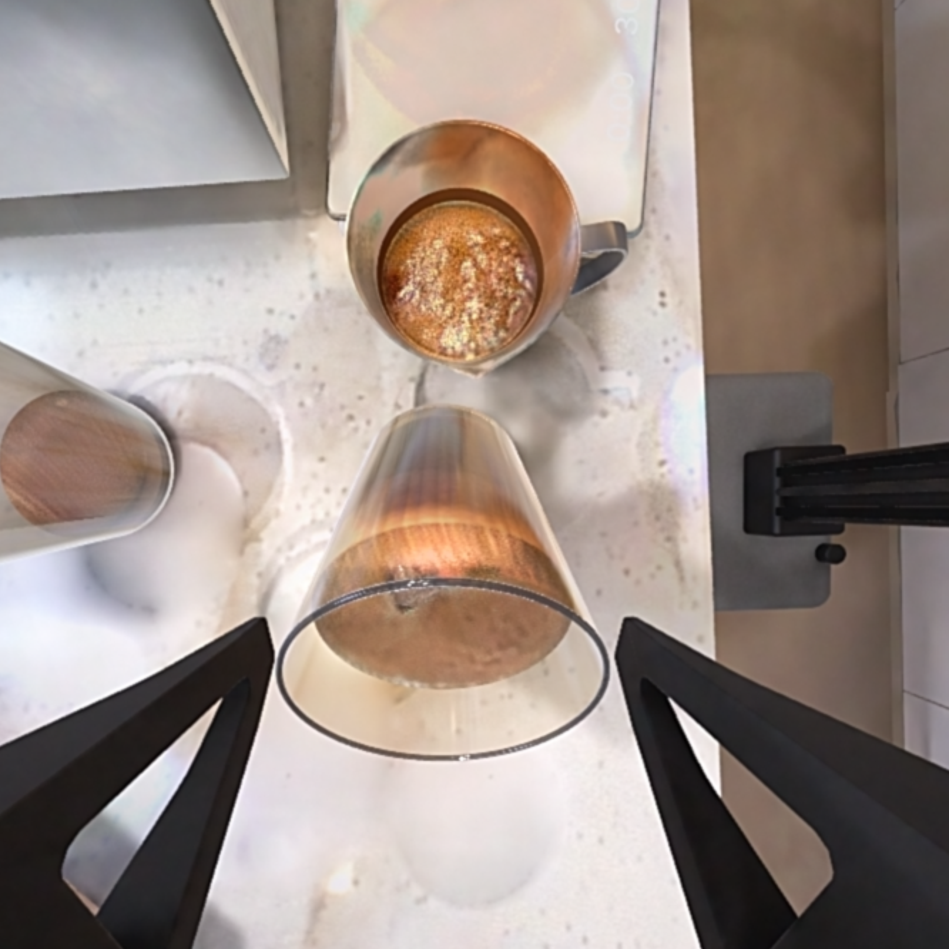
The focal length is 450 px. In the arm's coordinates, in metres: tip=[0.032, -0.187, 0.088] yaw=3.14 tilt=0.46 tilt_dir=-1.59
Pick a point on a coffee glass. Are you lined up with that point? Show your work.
Coffee glass: pixel (493, 643)
Going straight down, the gripper lands at: (444, 626)
Gap right in the picture: about 0.014 m
Gap up in the picture: about -0.006 m
Picture right, in the arm's axes = (cos(yaw), sin(yaw)) = (cos(3.14), sin(3.14)) = (-1.000, 0.002)
Picture up, in the arm's axes = (-sin(yaw), cos(yaw)) = (-0.002, -1.000)
Move = gap right * picture right + gap up * picture up = 0.014 * (-1.000, 0.002) + (-0.006) * (-0.002, -1.000) = (-0.014, 0.006) m
New position = tip + move = (0.032, -0.187) + (-0.014, 0.006) = (0.018, -0.181) m
Distance to move = sqrt((-0.014)^2 + 0.006^2) = 0.015 m
Lined up (within 0.02 m)? 0.015 < 0.02, so yes
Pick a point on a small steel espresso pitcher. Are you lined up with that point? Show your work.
Small steel espresso pitcher: pixel (448, 220)
Going straight down, the gripper lands at: (444, 626)
Gap right in the picture: about 0.002 m
Gap up in the picture: about 0.135 m
Picture right, in the arm's axes = (cos(yaw), sin(yaw)) = (cos(3.14), sin(3.14)) = (-1.000, 0.002)
Picture up, in the arm's axes = (-sin(yaw), cos(yaw)) = (-0.002, -1.000)
Move = gap right * picture right + gap up * picture up = 0.002 * (-1.000, 0.002) + 0.135 * (-0.002, -1.000) = (-0.002, -0.135) m
New position = tip + move = (0.032, -0.187) + (-0.002, -0.135) = (0.030, -0.322) m
Distance to move = sqrt((-0.002)^2 + (-0.135)^2) = 0.135 m
Lined up (within 0.02 m)? 0.135 >= 0.02, so no
